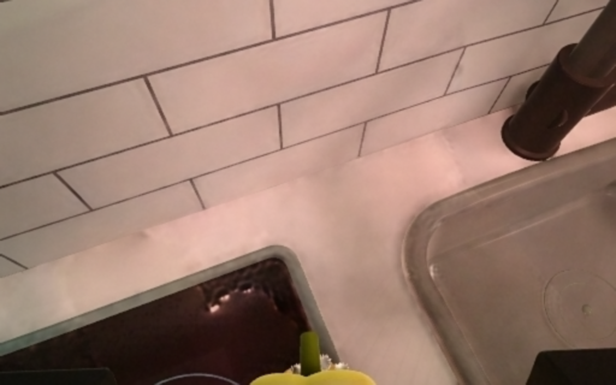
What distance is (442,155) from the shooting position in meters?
0.272

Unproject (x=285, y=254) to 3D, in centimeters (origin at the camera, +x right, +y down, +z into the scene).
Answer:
(-1.2, 3.4, 23.3)

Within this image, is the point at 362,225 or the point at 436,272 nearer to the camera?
the point at 362,225

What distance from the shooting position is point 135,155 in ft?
0.617

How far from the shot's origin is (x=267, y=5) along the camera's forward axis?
14.9cm

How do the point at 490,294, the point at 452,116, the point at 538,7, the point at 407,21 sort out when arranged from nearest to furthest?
the point at 407,21, the point at 538,7, the point at 452,116, the point at 490,294

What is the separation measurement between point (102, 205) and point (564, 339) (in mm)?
294

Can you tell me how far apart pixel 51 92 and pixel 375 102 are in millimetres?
148

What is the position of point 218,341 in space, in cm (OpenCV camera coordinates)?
(-4.4, 7.4, 21.1)

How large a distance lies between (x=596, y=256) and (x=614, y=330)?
0.171 feet

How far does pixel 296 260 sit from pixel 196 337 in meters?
0.064

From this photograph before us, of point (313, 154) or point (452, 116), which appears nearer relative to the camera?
point (313, 154)

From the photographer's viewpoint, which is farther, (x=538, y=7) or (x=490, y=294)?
(x=490, y=294)

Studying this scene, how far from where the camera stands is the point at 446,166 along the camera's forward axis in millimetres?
269

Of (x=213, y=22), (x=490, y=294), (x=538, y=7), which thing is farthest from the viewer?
(x=490, y=294)

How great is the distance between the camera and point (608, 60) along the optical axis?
20.7 centimetres

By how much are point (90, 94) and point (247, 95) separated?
2.39 inches

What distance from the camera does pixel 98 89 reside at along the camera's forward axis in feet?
0.496

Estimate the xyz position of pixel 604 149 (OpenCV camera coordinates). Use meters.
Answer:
(0.189, -0.027, 0.271)

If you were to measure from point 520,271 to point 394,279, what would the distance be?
0.126 m

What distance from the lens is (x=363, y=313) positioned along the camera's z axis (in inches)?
8.79

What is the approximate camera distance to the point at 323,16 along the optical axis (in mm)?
163

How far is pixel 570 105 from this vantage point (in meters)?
0.229
